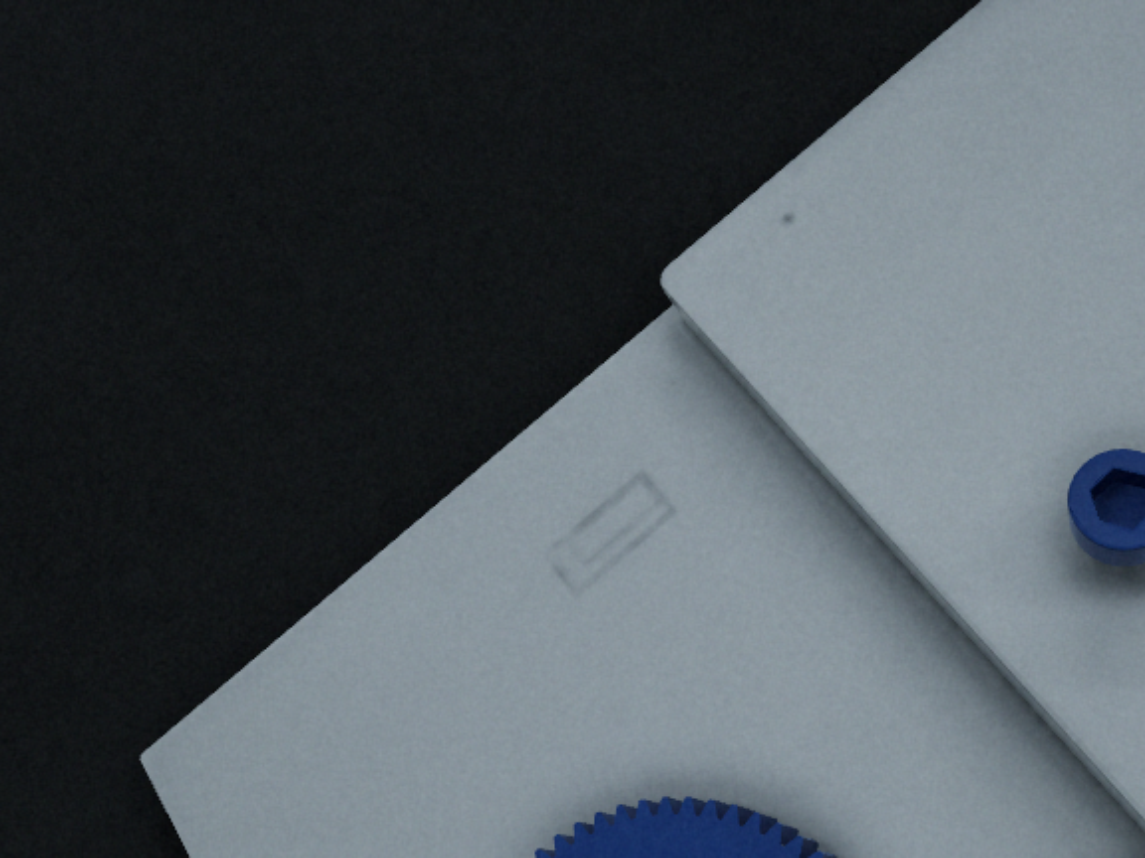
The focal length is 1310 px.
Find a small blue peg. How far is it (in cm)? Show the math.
Location: (1140, 499)
Opposite edges: (1124, 448), (1124, 566)
Size in pixels = 566 − 448 = 118 px
Actual size ≈ 1.4 cm
Distance = focal length × actual size ÷ size in pixels = 1310 × 1.4 ÷ 118 = 15.5 cm
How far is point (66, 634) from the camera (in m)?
0.231
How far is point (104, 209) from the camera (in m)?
0.265
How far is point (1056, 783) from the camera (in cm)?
17.2
